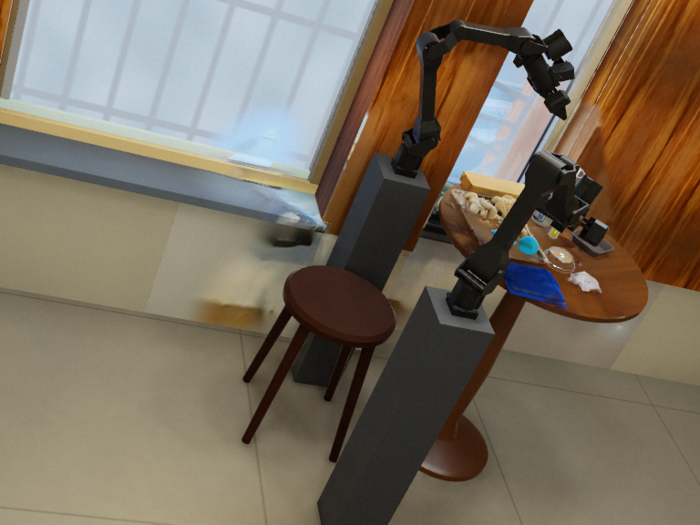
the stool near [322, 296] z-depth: 272 cm.
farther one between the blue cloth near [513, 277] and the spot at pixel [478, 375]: The spot at pixel [478, 375].
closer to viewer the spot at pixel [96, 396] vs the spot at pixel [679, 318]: The spot at pixel [96, 396].
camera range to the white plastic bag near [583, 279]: 264 cm.
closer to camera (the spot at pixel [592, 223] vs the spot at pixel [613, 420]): The spot at pixel [592, 223].
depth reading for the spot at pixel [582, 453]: 337 cm.
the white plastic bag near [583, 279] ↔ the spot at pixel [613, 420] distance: 113 cm.
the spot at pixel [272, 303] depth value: 321 cm.
